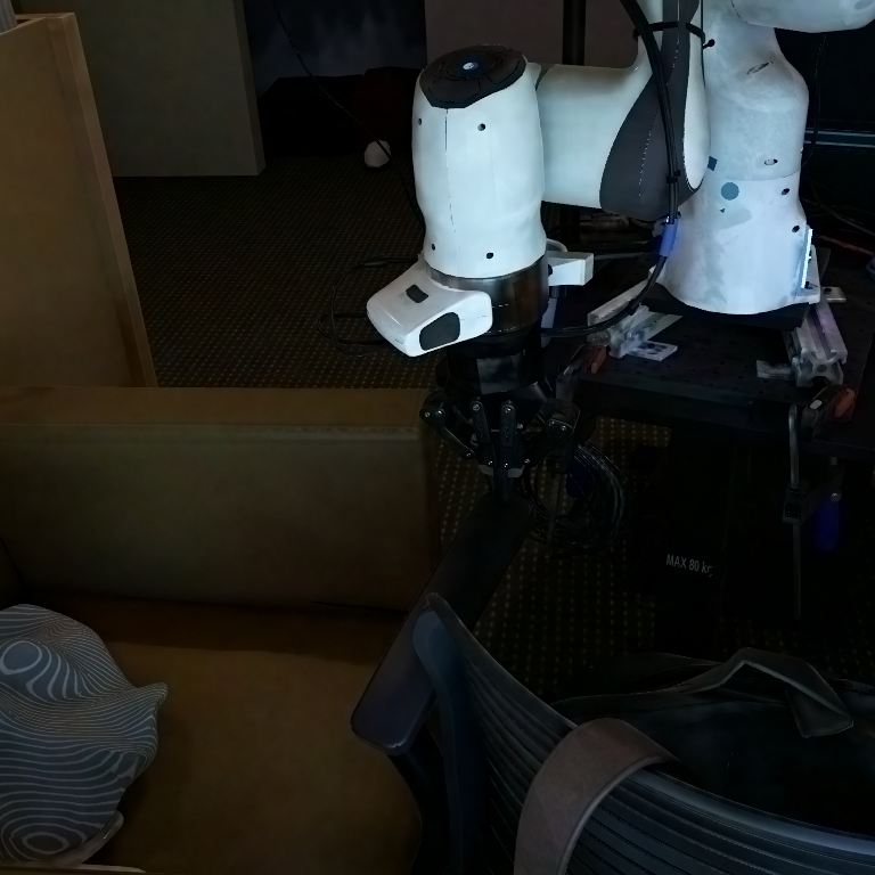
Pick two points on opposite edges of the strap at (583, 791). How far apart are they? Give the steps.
Real size ≈ 8.6 cm
Opposite edges: (517, 832), (660, 746)
Size in the image = √((660 - 517)² + (832 - 746)²) = 167 px
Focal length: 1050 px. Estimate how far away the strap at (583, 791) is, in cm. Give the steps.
Distance = focal length × real size / size in the image = 1050 × 8.6 / 167 = 54.1 cm
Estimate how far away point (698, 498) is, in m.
1.213
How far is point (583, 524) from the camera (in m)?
2.048
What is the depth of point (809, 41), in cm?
137.0
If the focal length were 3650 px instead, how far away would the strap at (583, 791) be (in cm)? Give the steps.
Distance = focal length × real size / size in the image = 3650 × 8.6 / 167 = 188.0 cm
